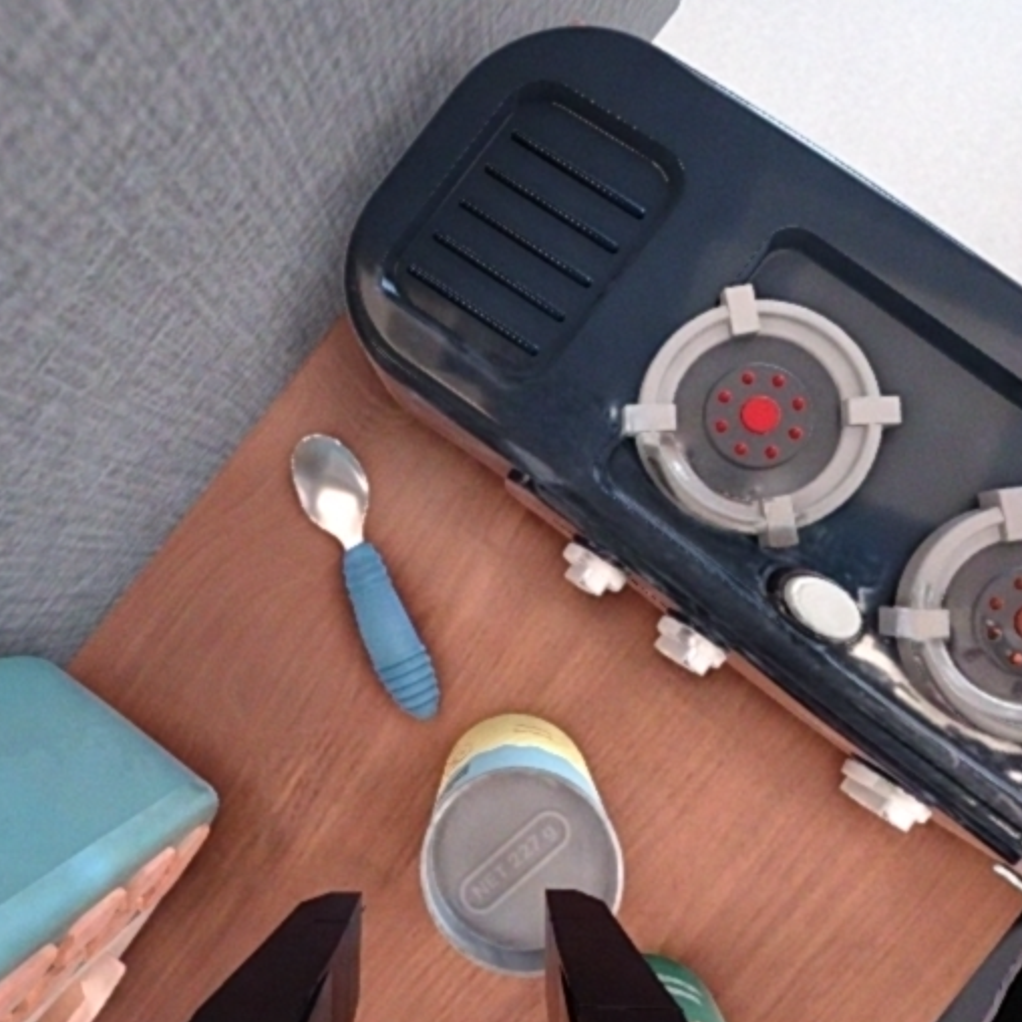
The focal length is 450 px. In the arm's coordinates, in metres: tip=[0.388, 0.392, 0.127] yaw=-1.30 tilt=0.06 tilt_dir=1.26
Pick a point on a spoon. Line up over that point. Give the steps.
Spoon: pixel (393, 652)
Going straight down, the gripper lands at: (470, 791)
Error right in the picture ≈ -0.034 m
Error up in the picture ≈ 0.041 m
Picture right, in the arm's axes = (cos(yaw), sin(yaw)) = (cos(-1.30), sin(-1.30)) = (0.267, -0.964)
Picture up, in the arm's axes = (-sin(yaw), cos(yaw)) = (0.964, 0.267)
Move = error right × picture right + error up × picture up = -0.034 × (0.267, -0.964) + 0.041 × (0.964, 0.267) = (0.030, 0.044) m
Target = tip + move = (0.388, 0.392) + (0.030, 0.044) = (0.418, 0.436) m
Length of the move = √(0.030² + 0.044²) = 0.053 m
Lined up to begin with (within 0.02 m)? 0.053 ≥ 0.02, so no
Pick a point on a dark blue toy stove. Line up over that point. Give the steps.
Dark blue toy stove: pixel (586, 268)
Going straight down, the gripper lands at: (470, 791)
Error right in the picture ≈ 0.043 m
Error up in the picture ≈ 0.187 m
Picture right, in the arm's axes = (cos(yaw), sin(yaw)) = (cos(-1.30), sin(-1.30)) = (0.267, -0.964)
Picture up, in the arm's axes = (-sin(yaw), cos(yaw)) = (0.964, 0.267)
Move = error right × picture right + error up × picture up = 0.043 × (0.267, -0.964) + 0.187 × (0.964, 0.267) = (0.192, 0.008) m
Target = tip + move = (0.388, 0.392) + (0.192, 0.008) = (0.580, 0.400) m
Length of the move = √(0.192² + 0.008²) = 0.192 m
Lined up to begin with (within 0.02 m)? 0.192 ≥ 0.02, so no
